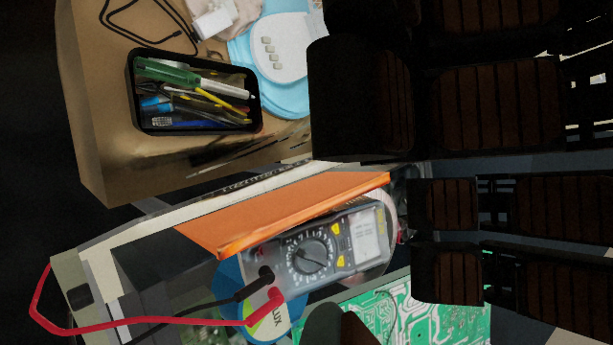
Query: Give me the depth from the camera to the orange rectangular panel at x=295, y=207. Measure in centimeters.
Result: about 22.1 centimeters
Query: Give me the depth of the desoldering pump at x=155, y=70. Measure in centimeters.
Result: about 35.9 centimeters
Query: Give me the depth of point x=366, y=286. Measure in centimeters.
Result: about 31.6 centimeters
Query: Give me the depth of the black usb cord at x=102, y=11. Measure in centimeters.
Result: about 35.6 centimeters
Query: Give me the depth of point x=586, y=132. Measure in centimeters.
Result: about 6.0 centimeters
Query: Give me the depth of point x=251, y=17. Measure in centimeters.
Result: about 46.5 centimeters
